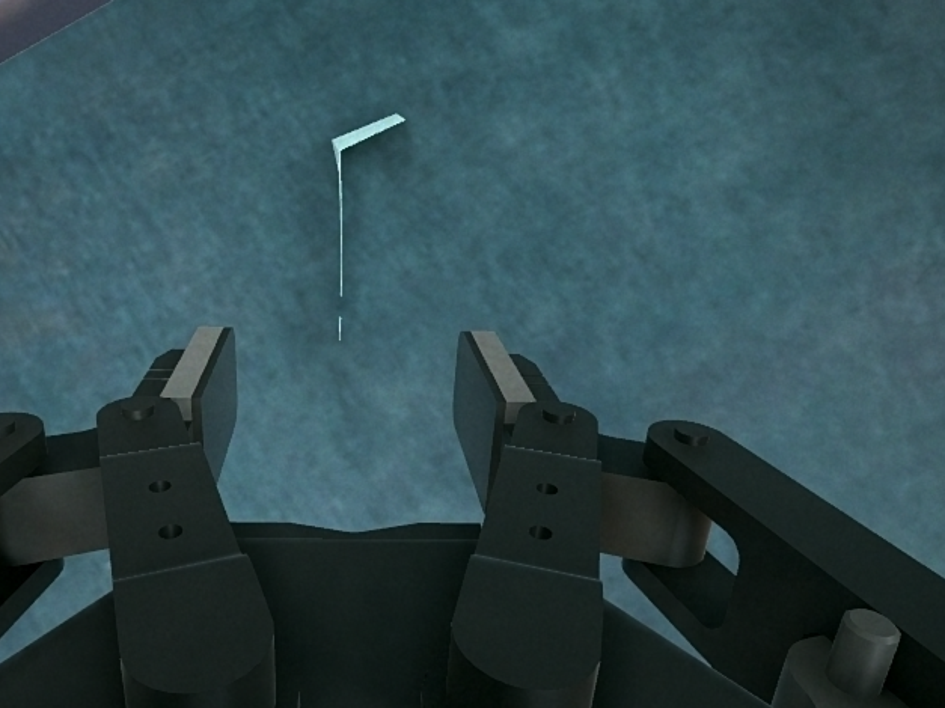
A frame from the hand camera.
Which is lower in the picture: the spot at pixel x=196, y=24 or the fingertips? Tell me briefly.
In the picture, the fingertips appear lower than the spot at pixel x=196, y=24.
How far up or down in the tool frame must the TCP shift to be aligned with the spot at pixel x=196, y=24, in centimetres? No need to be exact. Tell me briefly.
It's 7 centimetres up.
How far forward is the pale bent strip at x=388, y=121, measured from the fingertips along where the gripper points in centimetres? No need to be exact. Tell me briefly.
9 centimetres ahead.
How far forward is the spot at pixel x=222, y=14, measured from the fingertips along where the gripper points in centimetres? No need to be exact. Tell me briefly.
11 centimetres ahead.
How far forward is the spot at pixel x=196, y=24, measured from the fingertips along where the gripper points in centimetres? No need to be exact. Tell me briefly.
10 centimetres ahead.
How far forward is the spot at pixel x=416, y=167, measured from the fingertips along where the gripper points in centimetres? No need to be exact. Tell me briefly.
10 centimetres ahead.
